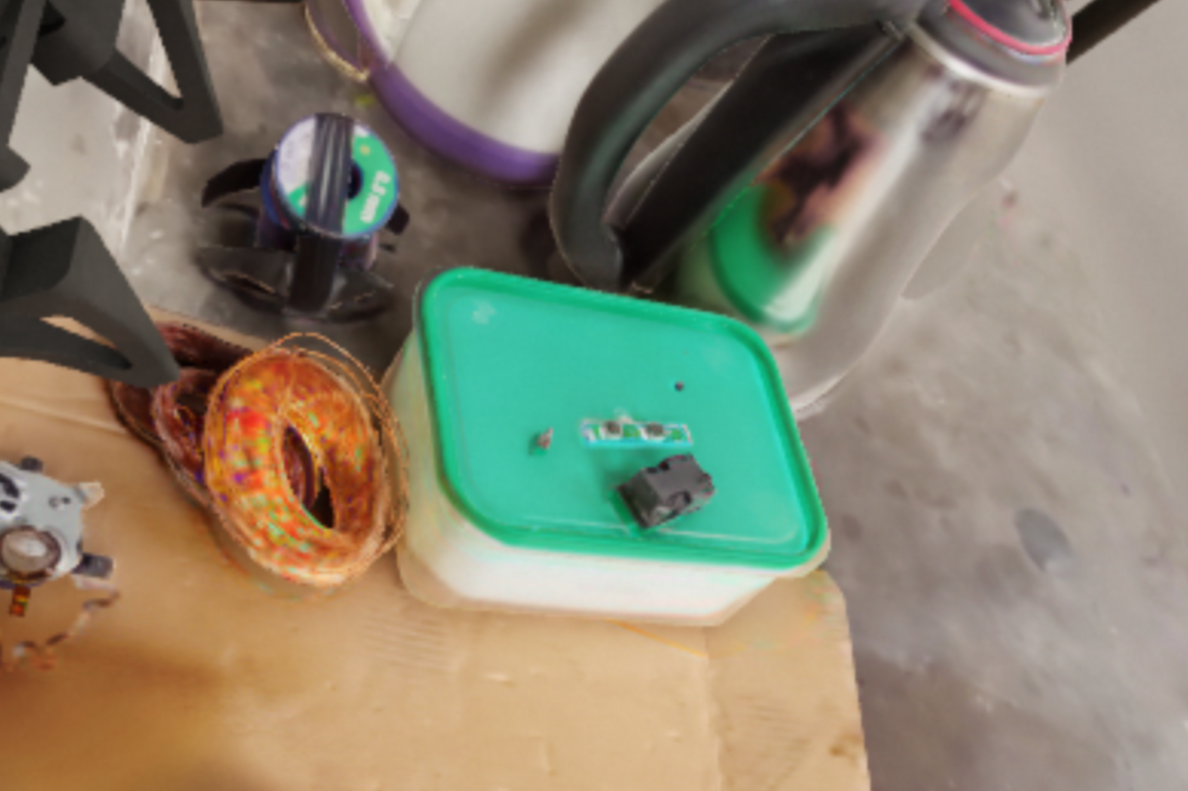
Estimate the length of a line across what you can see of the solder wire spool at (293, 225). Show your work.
True size: about 10.1 cm
Endpoints: (207, 265), (399, 178)
Size in pixels = sqrt((399 - 207)^2 + (265 - 178)^2) = 211 px
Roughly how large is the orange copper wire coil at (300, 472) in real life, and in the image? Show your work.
True size: about 10.2 cm
Endpoints: (283, 348), (316, 589)
Size in pixels = sqrt((316 - 283)^2 + (589 - 348)^2) = 243 px
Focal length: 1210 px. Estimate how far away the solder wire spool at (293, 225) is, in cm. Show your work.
Depth = focal length * true size / size in pixels = 1210 * 10.1 / 211 = 57.9 cm
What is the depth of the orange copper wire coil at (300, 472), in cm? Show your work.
Depth = focal length * true size / size in pixels = 1210 * 10.2 / 243 = 50.8 cm
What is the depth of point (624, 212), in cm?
66.2
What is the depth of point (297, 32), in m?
0.72
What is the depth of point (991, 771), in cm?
63.1
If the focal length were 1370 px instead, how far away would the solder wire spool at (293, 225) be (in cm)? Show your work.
Depth = focal length * true size / size in pixels = 1370 * 10.1 / 211 = 65.6 cm
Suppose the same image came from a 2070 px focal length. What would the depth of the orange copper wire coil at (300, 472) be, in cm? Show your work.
Depth = focal length * true size / size in pixels = 2070 * 10.2 / 243 = 86.9 cm
